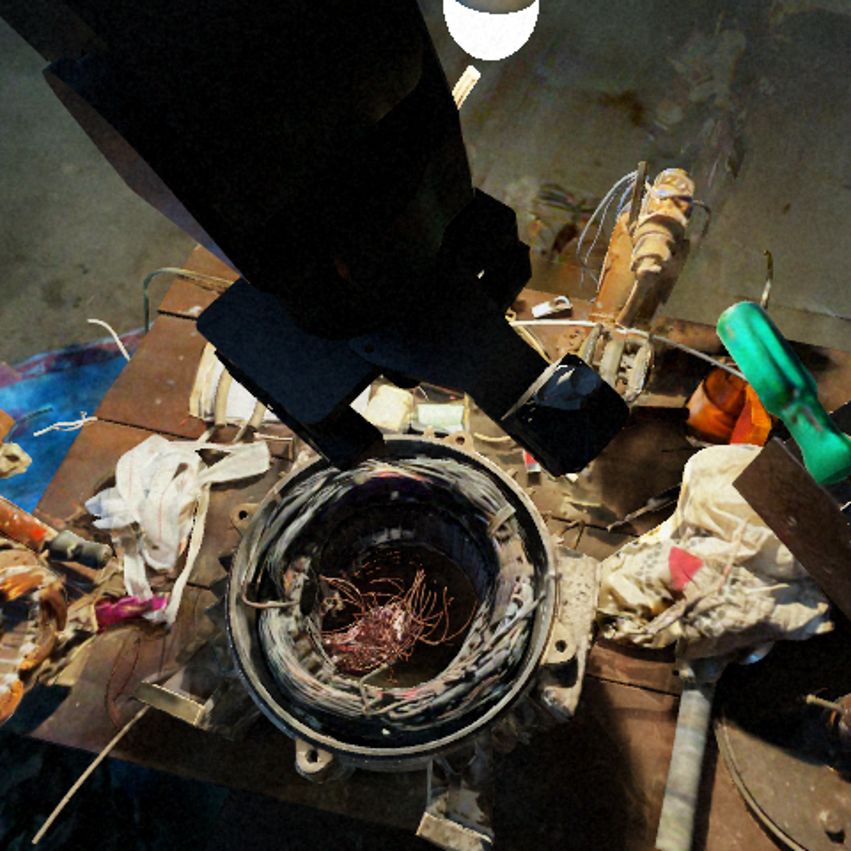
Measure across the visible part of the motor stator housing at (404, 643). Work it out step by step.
Actual size ~ 28.8 cm
Edges: (230, 513), (530, 737)
Apparent size = sqrt((530 - 230)**2 + (737 - 513)**2) = 374 px
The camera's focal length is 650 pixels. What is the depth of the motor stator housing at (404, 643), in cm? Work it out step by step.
Distance from the camera = focal length * actual size / apparent size = 650 * 28.8 / 374 = 50.1 cm
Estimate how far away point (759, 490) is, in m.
0.458
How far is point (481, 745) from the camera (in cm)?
45.6
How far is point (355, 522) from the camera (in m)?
0.567
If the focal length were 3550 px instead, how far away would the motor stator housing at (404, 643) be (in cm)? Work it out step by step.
Distance from the camera = focal length * actual size / apparent size = 3550 * 28.8 / 374 = 273.4 cm
